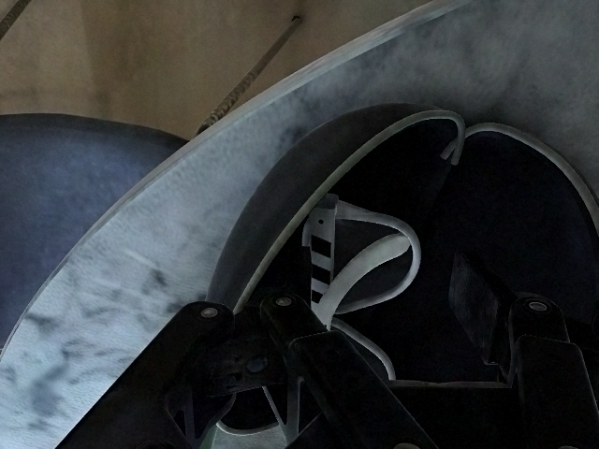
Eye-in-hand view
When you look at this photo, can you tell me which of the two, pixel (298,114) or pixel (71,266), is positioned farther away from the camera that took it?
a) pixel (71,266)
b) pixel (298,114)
a
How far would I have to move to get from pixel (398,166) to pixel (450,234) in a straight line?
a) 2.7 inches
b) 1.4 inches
b
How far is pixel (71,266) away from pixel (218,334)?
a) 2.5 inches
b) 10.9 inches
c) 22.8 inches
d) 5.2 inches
d
